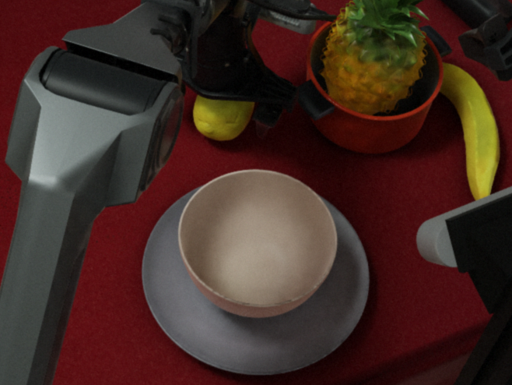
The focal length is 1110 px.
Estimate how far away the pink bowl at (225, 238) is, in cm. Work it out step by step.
True size ≈ 15.0 cm
Opposite edges: (189, 276), (327, 207)
Size in the image = √((327 - 189)² + (276 - 207)²) = 154 px
Depth = focal length · true size / size in the image = 1110 · 15.0 / 154 = 108.1 cm
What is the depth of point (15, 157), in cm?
71.1
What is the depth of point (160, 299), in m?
1.050
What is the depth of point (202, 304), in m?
1.064
